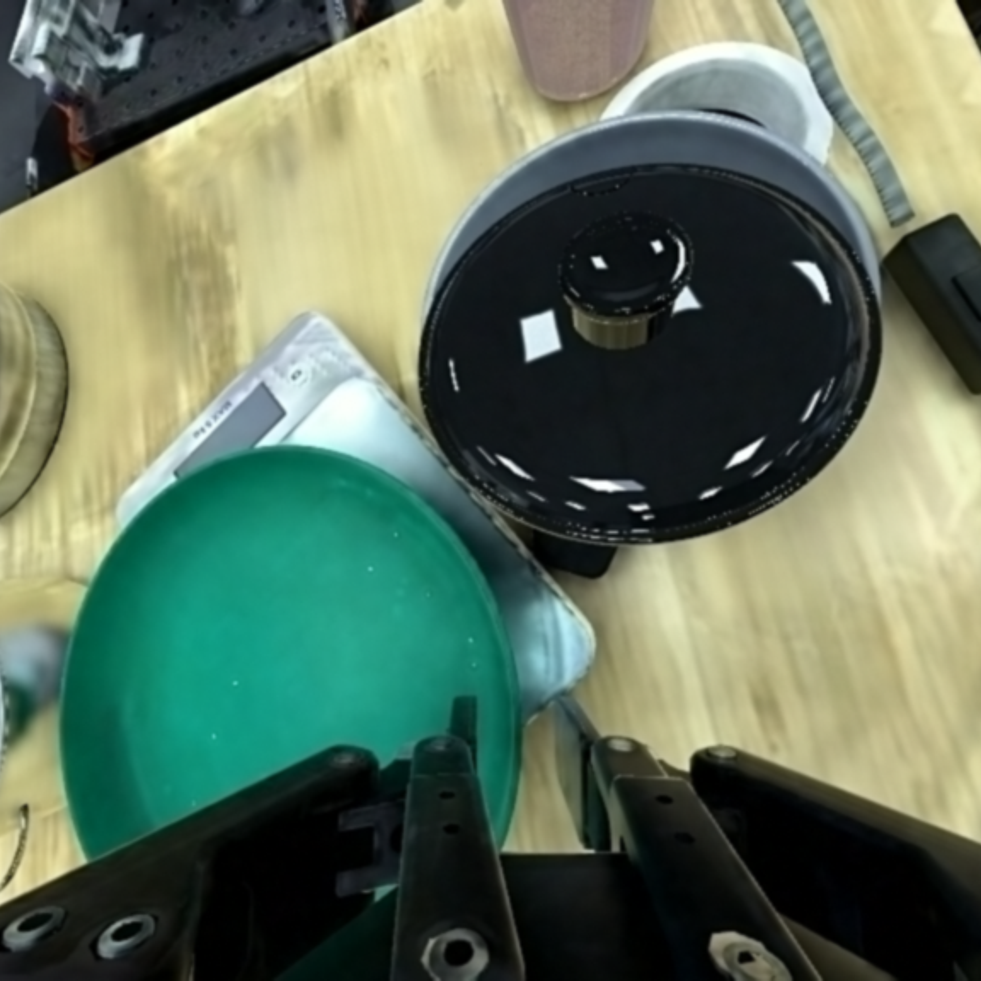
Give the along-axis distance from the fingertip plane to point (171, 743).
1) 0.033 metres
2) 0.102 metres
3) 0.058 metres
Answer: 3
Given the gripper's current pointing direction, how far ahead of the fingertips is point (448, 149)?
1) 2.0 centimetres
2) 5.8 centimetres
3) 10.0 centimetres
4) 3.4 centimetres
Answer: 2
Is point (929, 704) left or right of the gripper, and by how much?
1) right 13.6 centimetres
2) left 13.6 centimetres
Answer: 1
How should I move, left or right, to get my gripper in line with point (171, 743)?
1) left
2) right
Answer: 1
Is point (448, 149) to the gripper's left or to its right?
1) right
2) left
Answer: 2
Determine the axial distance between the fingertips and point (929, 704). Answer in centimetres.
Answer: 1.3 centimetres.
